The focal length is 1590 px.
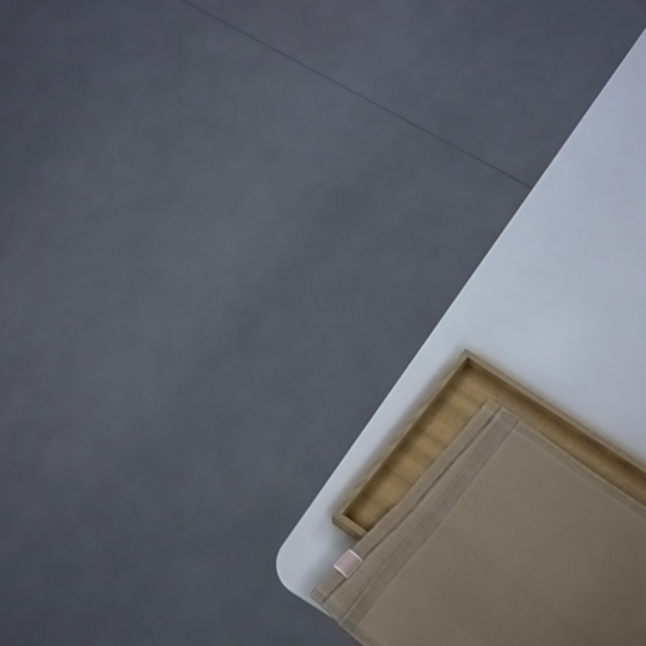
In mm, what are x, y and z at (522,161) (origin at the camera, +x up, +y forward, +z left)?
(301, 2961, -370)

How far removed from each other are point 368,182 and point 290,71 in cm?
29.6

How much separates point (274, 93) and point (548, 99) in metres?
0.522

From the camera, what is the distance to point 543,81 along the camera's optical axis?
119.81 inches

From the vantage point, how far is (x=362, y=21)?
10.250 feet

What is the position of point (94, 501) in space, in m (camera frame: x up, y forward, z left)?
(-0.300, 2.673, 0.383)

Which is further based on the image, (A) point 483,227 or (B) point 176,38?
(B) point 176,38

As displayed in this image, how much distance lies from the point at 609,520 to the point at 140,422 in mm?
1151

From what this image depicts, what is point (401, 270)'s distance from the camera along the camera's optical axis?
2861mm

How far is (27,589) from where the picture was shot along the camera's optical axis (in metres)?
2.605

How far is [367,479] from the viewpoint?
1.793m

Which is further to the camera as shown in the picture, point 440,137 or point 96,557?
point 440,137

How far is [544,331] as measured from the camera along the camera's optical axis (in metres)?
1.904

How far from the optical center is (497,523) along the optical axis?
1.778m

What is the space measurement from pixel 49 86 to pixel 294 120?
484 mm

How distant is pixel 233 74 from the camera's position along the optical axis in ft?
10.087

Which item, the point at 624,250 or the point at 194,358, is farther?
the point at 194,358
